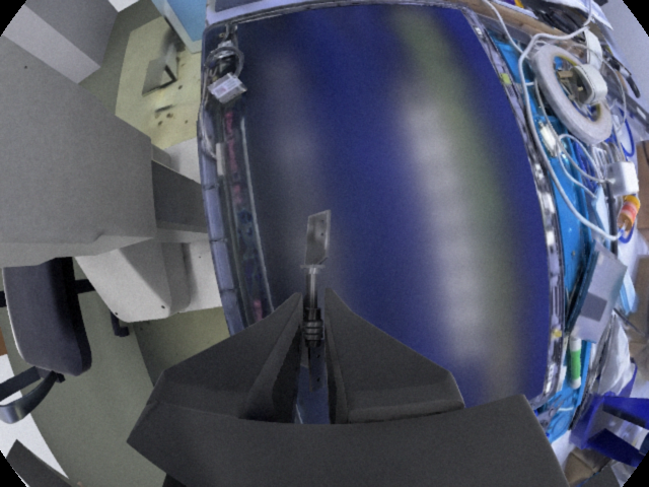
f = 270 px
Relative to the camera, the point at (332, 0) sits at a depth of sixteen centimetres.
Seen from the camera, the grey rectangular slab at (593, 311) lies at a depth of fifteen centimetres.
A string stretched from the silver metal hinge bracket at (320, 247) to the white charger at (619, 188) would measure thirty centimetres.
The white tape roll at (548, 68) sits fifteen centimetres from the camera.
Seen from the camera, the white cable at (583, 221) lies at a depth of fourteen centimetres.
